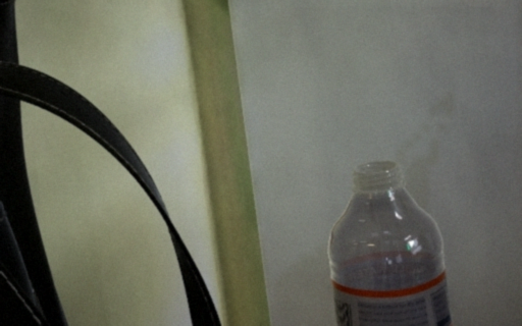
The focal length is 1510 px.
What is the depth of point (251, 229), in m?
1.535
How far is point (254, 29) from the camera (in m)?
1.364
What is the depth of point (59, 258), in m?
1.236
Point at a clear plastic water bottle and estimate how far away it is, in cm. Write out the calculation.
Location: (393, 230)
Edges: (328, 252), (442, 240)
Apparent span = √((442 − 328)² + (252 − 240)²) = 115 px
Actual span ≈ 6.2 cm
Distance = focal length × actual span / apparent span = 1510 × 6.2 / 115 = 81.4 cm
